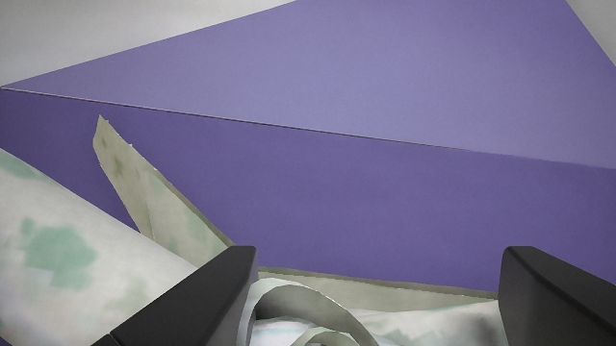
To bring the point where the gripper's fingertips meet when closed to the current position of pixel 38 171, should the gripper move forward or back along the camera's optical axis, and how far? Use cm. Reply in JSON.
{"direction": "forward", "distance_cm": 3.0}

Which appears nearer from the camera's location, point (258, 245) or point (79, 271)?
point (79, 271)

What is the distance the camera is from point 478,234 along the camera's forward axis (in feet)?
0.740

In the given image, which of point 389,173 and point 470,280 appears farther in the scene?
point 389,173

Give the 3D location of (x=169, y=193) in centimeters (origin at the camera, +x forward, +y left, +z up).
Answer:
(17.1, 3.5, -0.5)

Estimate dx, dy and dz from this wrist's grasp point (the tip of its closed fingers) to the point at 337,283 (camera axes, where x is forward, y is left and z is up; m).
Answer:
(0.043, 0.003, -0.008)

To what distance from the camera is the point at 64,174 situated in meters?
0.238

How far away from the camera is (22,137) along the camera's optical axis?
246 mm

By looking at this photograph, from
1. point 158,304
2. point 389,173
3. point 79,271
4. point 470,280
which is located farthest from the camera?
point 389,173

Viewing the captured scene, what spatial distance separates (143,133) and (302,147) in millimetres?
58

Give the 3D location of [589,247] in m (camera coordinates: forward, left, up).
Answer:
(0.223, -0.093, -0.025)

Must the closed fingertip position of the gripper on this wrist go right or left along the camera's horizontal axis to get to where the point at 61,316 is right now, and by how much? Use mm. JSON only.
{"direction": "left", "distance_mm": 50}

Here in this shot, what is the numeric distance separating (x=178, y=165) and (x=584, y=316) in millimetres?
182

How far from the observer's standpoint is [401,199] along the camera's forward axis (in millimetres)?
232

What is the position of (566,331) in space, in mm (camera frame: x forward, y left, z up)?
(81, -31, -19)

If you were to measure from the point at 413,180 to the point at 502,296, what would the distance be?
13.5 centimetres

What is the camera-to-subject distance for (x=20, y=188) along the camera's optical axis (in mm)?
124

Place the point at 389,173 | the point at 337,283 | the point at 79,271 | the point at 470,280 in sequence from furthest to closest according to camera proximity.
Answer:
the point at 389,173, the point at 470,280, the point at 337,283, the point at 79,271

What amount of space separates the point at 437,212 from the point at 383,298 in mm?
85

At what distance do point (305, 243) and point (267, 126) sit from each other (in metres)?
0.050

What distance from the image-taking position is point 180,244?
0.173 metres

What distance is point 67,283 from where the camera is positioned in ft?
0.372

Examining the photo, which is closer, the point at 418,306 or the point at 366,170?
the point at 418,306

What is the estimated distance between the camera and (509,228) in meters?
0.227

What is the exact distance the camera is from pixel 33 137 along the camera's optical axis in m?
0.246

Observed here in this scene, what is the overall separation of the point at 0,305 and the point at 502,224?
0.164 metres

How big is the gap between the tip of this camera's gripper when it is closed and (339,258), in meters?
0.116
